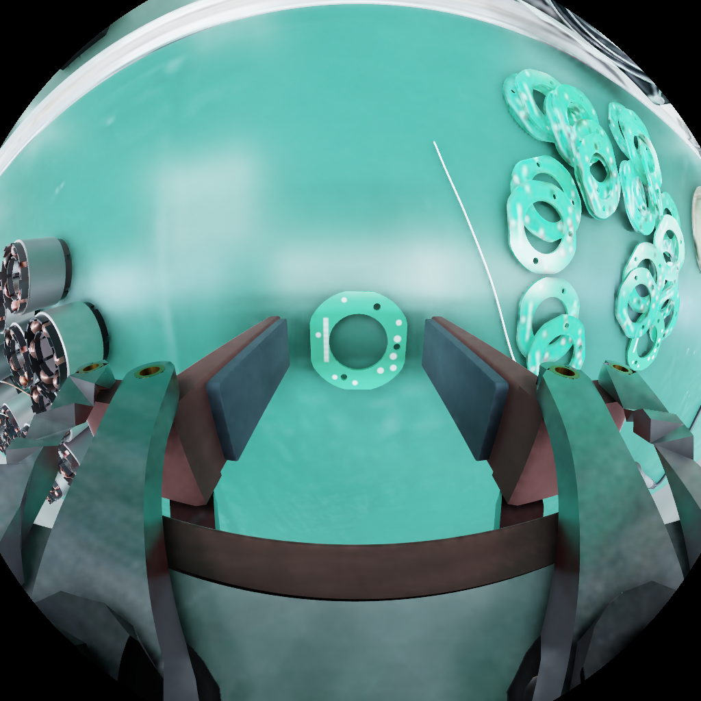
Q: With a tolerance of 49mm, is the gripper pointed at pixel column 391, row 296? Yes or no?
A: yes
Q: how should u move the fingers to reach pixel column 341, row 427 (side, height, depth)
(Unit: mm) Reply in plain English.
A: Pixel column 341, row 427 is 6mm left, 46mm down and 7mm forward.
Q: I need to point straight at pixel column 450, row 164. How much left/right, how much up/down? (Unit: mm) Reply in plain English.
A: Move 39mm right and 75mm up.
Q: How far is pixel column 450, row 164 beyond where the jaws currently end, along the gripper axis? (Unit: mm) Reply in plain English.
A: Roughly 7mm.
